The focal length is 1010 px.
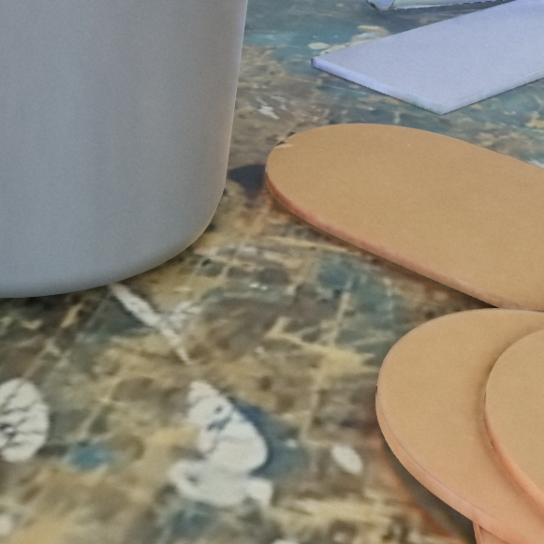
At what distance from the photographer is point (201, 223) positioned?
9.01 inches

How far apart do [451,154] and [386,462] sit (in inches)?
4.93

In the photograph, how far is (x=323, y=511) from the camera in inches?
6.51

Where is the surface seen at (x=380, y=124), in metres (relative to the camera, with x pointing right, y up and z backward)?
(0.032, 0.043, -0.293)

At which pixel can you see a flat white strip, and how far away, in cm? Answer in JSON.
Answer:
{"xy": [520, 45], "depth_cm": 35.9}

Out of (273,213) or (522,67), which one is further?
(522,67)

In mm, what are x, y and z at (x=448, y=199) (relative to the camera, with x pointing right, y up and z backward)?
(45, 18, -255)

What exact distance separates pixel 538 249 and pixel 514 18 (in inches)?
7.02

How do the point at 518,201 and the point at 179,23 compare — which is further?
the point at 518,201

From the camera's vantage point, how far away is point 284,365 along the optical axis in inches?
7.81

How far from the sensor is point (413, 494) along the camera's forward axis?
6.68 inches

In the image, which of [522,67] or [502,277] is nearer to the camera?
[502,277]

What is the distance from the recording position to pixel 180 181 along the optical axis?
0.212 metres

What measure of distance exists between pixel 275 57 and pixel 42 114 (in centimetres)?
17.3

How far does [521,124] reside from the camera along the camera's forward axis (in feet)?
1.012

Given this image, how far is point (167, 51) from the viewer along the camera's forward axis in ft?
0.627

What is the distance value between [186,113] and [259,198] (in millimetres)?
57

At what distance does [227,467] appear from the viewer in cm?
17.3
